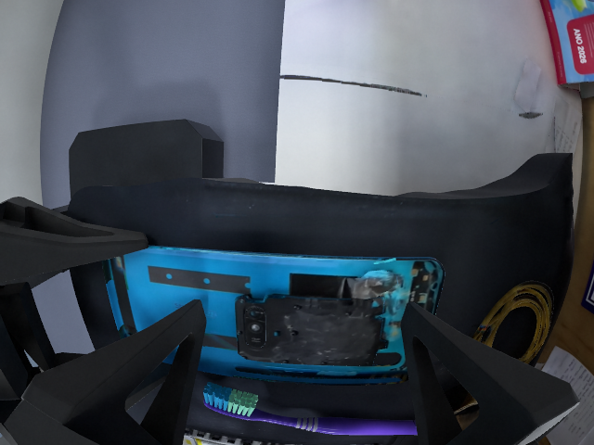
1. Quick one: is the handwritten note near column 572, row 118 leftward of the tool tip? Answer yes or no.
no
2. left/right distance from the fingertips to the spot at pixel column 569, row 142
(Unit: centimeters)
Estimate: 35.8 cm to the right.
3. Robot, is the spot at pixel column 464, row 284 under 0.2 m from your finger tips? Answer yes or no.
yes
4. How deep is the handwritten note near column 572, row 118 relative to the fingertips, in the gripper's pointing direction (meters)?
Close to 0.180 m.
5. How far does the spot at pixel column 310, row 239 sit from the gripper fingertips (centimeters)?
3.2 cm, roughly.
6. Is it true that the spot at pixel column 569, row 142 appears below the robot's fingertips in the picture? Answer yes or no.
No.
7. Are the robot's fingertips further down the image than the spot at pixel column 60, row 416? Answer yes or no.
No.
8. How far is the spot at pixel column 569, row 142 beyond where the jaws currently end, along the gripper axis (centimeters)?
17.3 cm ahead.
